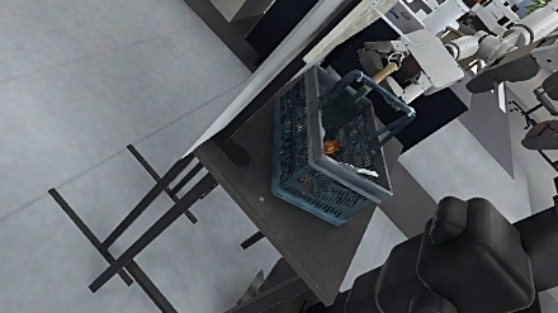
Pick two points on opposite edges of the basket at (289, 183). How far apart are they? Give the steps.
True span ≈ 32.1 cm
Edge pixels: (314, 215), (356, 69)
Span in pixels = √((356 - 314)² + (215 - 69)²) = 152 px
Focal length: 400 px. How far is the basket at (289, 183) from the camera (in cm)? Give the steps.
Depth = focal length · true span / span in pixels = 400 · 32.1 / 152 = 84.5 cm
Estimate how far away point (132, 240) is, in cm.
153.7
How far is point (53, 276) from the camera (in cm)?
130.7
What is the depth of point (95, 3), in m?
2.180
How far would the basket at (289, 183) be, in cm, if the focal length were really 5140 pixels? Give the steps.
Depth = focal length · true span / span in pixels = 5140 · 32.1 / 152 = 1085.5 cm
